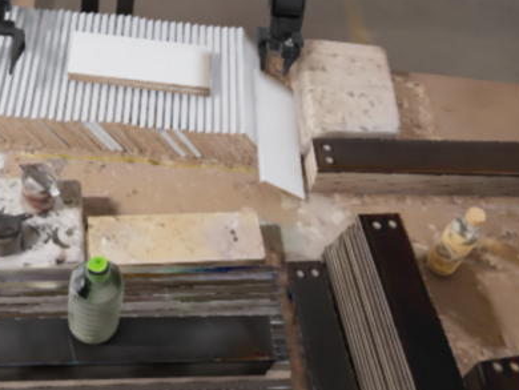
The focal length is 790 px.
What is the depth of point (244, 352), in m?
1.257
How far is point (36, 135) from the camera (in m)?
1.635
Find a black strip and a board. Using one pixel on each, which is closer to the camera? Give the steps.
Black strip: at (28, 344), depth ≈ 122.4 cm
Board: at (282, 108), depth ≈ 176.3 cm
Depths: 122.4 < 176.3
Answer: black strip
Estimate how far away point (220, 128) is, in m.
1.627
